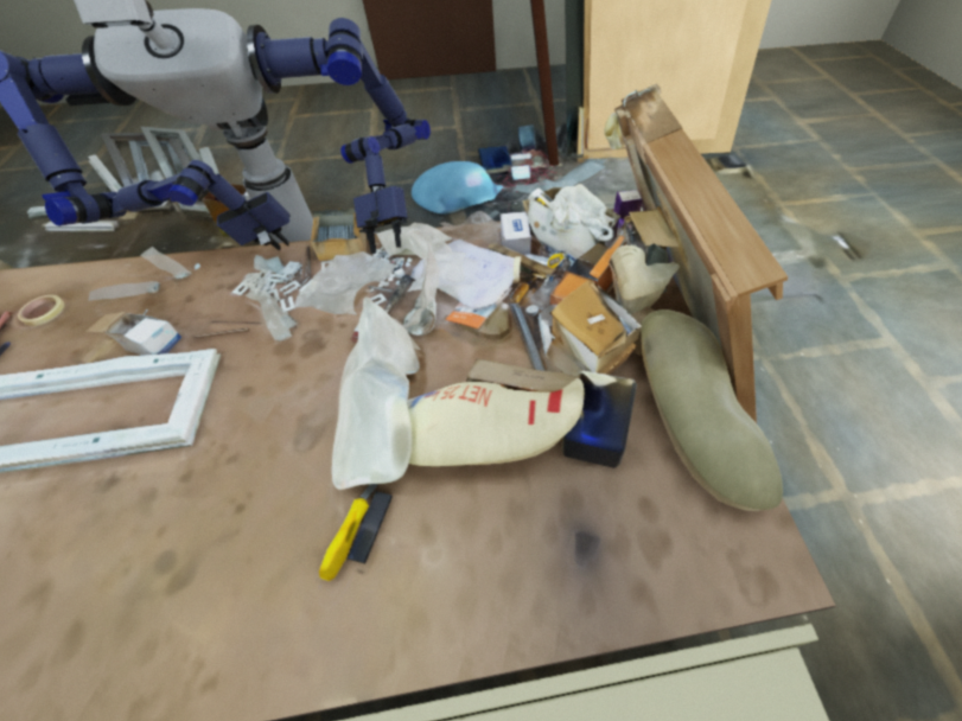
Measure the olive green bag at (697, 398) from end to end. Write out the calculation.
Actual size ≈ 44.6 cm
Edges: (653, 311), (755, 511)
Apparent size = √((755 - 653)² + (511 - 311)²) = 225 px
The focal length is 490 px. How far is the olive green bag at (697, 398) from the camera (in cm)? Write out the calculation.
Distance from the camera = focal length × actual size / apparent size = 490 × 44.6 / 225 = 97.1 cm
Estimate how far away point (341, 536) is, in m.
0.936
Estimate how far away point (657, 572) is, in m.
0.921
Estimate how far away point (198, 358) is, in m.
1.210
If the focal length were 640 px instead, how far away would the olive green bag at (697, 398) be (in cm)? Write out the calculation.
Distance from the camera = focal length × actual size / apparent size = 640 × 44.6 / 225 = 126.9 cm
